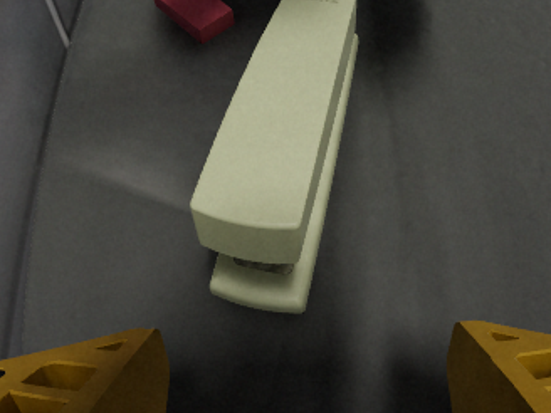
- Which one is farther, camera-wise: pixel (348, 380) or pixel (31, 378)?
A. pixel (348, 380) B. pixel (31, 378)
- A.
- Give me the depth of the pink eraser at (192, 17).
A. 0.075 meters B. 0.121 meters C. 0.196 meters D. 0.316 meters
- C.
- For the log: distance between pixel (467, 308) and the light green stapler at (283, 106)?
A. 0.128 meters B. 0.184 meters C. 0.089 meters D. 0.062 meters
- C.
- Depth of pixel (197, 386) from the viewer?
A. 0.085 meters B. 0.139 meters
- B.
